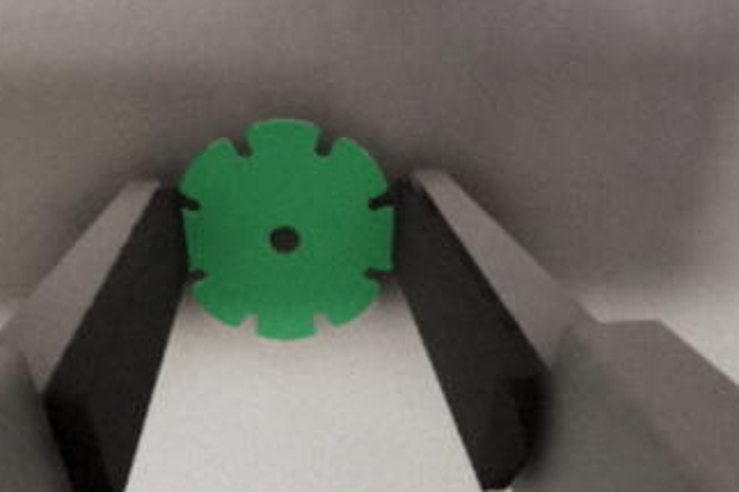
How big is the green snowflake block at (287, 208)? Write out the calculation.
Real span ~ 3.3 cm
Edge pixels: (281, 119), (297, 338)
Span in pixels = sqrt((297 - 281)**2 + (338 - 119)**2) = 220 px
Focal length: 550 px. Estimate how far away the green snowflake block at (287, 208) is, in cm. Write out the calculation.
Depth = focal length * real span / span in pixels = 550 * 3.3 / 220 = 8.2 cm
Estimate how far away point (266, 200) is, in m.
0.08
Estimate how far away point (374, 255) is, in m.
0.08
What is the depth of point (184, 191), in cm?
7.7
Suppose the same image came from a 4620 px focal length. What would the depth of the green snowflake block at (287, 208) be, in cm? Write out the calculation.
Depth = focal length * real span / span in pixels = 4620 * 3.3 / 220 = 69.3 cm
